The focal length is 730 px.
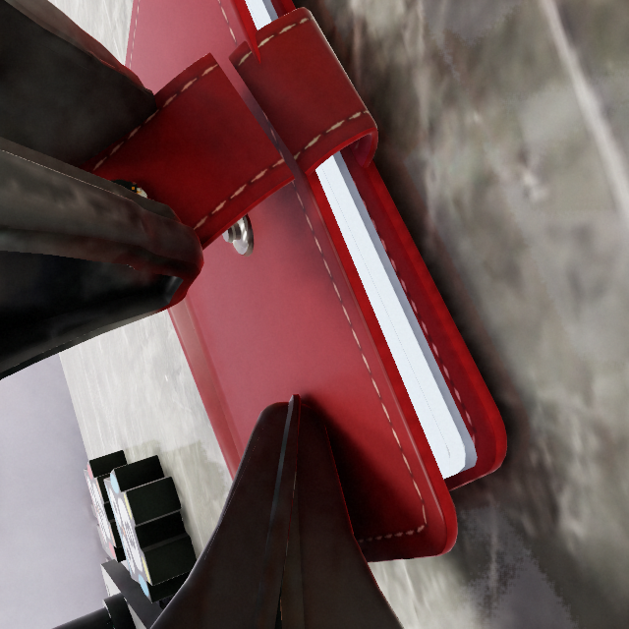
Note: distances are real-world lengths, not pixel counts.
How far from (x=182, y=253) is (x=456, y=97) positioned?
35mm

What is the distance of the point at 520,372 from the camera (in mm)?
83

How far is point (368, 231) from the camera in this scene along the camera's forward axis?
99 millimetres

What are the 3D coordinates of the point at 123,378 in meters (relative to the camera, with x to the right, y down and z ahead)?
(-0.088, 0.030, 0.337)

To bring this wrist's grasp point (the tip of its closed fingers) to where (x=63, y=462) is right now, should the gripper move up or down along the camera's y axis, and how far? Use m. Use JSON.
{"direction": "down", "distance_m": 0.101}

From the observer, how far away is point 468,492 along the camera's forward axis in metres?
0.099

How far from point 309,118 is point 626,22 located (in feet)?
0.126

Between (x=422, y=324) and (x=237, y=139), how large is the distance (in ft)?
0.107

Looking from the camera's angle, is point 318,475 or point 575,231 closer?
point 575,231

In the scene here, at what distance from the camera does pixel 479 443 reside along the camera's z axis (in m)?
0.089

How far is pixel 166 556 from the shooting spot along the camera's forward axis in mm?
277

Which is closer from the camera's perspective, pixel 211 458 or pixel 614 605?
pixel 614 605

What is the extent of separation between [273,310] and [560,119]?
0.053m

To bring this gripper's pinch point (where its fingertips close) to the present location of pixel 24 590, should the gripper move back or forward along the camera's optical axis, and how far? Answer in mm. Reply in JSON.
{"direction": "forward", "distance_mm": 495}

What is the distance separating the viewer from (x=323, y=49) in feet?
0.299

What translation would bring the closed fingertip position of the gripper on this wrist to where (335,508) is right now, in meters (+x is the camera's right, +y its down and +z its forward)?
(0.006, -0.005, -0.026)

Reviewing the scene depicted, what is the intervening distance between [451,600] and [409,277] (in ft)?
0.170

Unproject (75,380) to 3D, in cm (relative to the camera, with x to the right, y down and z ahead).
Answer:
(-17.5, 4.9, 53.6)

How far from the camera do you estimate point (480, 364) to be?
8.9 cm

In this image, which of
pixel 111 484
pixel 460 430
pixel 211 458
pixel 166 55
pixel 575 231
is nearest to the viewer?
pixel 575 231

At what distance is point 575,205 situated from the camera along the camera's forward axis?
70mm

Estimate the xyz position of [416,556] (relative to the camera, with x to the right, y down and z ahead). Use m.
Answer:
(0.012, 0.029, 0.089)

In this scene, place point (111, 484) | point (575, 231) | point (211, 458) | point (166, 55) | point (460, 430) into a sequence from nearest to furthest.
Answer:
point (575, 231) < point (460, 430) < point (166, 55) < point (211, 458) < point (111, 484)

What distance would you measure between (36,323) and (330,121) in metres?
0.041

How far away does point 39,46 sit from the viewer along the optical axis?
2.99 inches

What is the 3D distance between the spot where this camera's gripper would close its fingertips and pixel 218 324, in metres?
0.037

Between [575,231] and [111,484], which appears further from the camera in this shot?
[111,484]
